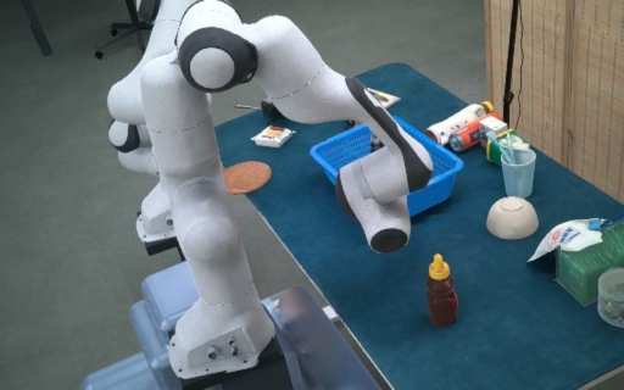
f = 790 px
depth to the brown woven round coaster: 220 cm
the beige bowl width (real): 11 cm
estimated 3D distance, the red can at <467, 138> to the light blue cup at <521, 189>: 26 cm
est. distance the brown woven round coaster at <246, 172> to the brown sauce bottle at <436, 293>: 82 cm
